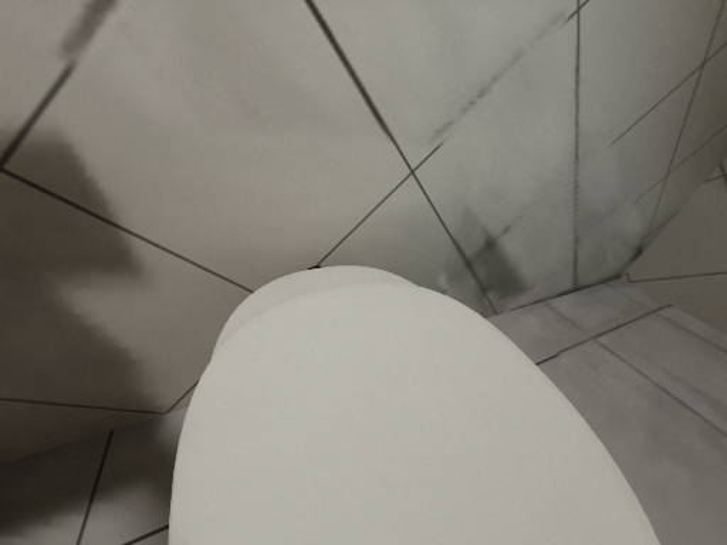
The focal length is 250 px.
> I'd like the distance from the camera to the spot at [124, 426]. Tell me briefly.
The distance between the lens and the spot at [124, 426] is 22.7 inches.
> In this picture, how far from the camera is the spot at [554, 318]? Tell me briefly.
The z-distance from the camera to the spot at [554, 318] is 41.6 inches.
> Does the gap between the lens and the spot at [372, 449] exceed 20 inches? True or false?
False
> distance from camera to the spot at [463, 325]? Tell me briefly.
Relative to the camera, the spot at [463, 325] sits at a depth of 14.3 inches.
> distance camera the spot at [155, 435]
Tell me briefly.
The estimated depth of the spot at [155, 435] from the camera is 22.4 inches.
